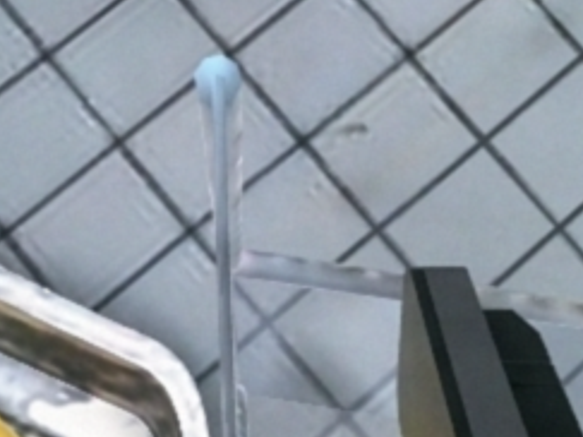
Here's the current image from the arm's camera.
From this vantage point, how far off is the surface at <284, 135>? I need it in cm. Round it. Approximately 39 cm.
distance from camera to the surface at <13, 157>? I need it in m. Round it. That's 0.39 m.
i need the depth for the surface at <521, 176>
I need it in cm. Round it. Somewhere near 40 cm.
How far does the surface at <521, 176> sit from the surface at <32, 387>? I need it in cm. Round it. It's about 17 cm.
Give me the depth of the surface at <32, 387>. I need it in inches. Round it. The camera is 15 in from the surface at <32, 387>.
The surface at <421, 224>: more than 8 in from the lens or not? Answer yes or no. yes
